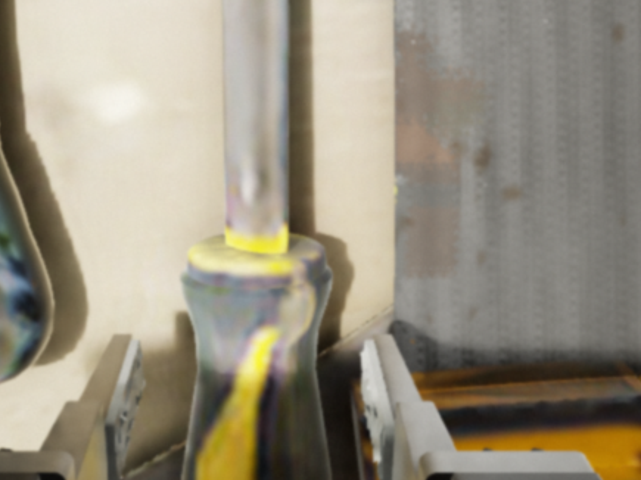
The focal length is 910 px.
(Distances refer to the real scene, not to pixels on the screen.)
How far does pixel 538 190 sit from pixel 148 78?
10.2 centimetres

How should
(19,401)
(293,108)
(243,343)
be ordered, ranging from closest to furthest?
1. (243,343)
2. (293,108)
3. (19,401)

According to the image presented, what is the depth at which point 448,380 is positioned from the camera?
24.5cm

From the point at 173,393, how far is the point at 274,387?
5.3 centimetres

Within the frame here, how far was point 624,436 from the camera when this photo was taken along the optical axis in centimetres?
24.0

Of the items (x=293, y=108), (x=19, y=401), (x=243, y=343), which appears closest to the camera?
(x=243, y=343)

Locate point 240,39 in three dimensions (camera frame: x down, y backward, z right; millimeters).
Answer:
(-46, -208, -18)

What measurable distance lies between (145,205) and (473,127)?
8.8cm

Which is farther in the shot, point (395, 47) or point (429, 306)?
point (429, 306)

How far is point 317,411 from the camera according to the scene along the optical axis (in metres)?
0.230

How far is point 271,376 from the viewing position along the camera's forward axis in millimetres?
217

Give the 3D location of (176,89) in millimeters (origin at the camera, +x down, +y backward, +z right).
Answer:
(-39, -232, -37)

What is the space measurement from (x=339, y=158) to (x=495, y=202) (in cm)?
4.2

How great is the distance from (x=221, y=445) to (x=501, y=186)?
0.308ft

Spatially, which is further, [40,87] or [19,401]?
[19,401]

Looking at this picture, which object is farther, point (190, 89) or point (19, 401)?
point (19, 401)

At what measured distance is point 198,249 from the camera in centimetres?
22.1

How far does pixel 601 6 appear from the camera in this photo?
0.216 m

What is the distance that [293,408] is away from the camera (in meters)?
0.222

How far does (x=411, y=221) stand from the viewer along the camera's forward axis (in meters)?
0.230

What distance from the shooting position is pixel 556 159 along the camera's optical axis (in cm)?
22.7

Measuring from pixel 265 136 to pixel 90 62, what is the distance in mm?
53

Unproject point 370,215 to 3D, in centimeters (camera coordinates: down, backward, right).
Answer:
(-0.7, -24.6, 1.3)
